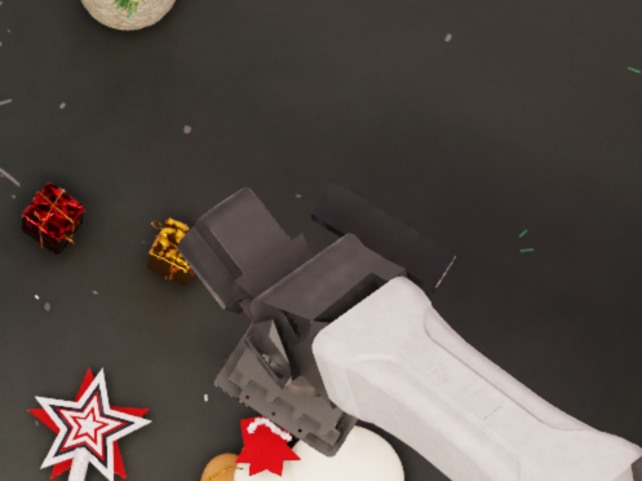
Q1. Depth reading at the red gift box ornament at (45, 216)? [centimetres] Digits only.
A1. 118.6

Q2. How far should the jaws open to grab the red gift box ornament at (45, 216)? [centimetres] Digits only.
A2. 3.8

